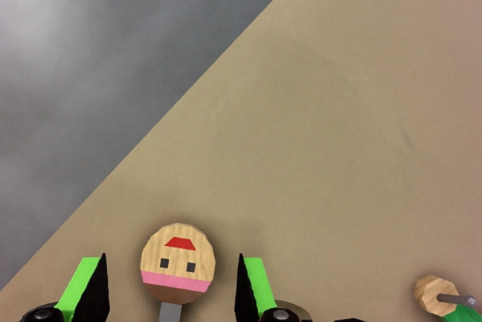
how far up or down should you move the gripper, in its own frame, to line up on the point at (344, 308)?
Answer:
down: 0.033 metres
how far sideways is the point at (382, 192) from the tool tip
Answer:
right: 0.104 metres
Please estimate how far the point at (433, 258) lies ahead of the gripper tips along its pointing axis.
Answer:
0.039 metres
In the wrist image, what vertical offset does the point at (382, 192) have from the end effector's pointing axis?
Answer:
up: 0.023 metres
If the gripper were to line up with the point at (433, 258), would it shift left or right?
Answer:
right
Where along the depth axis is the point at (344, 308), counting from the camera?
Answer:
0.215 metres
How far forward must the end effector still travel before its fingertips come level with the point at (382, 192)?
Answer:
0.048 metres
